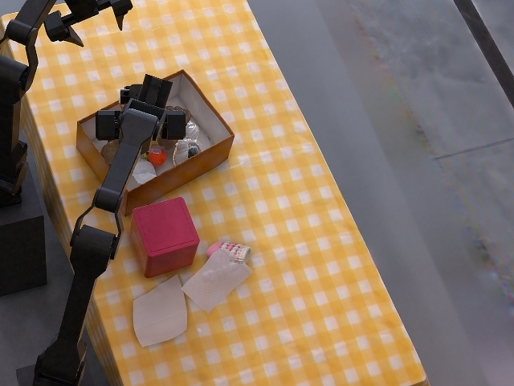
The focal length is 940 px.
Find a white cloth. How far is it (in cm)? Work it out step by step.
Location: (162, 319)
Endpoints: (133, 320), (185, 302)
Span in the image = √((185 − 133)² + (320 − 302)²) = 55 px
Real span ≈ 11.7 cm
Distance = focal length × real span ÷ span in the image = 940 × 11.7 ÷ 55 = 200.0 cm
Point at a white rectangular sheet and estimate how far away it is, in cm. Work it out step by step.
Location: (208, 297)
Endpoints: (195, 303), (234, 260)
Span in the image = √((234 − 195)² + (303 − 260)²) = 58 px
Real span ≈ 12.3 cm
Distance = focal length × real span ÷ span in the image = 940 × 12.3 ÷ 58 = 199.3 cm
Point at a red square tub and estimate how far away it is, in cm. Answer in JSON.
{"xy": [185, 260], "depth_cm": 202.7}
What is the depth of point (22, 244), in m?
2.15
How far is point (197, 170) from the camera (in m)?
2.15
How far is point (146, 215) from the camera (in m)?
1.98
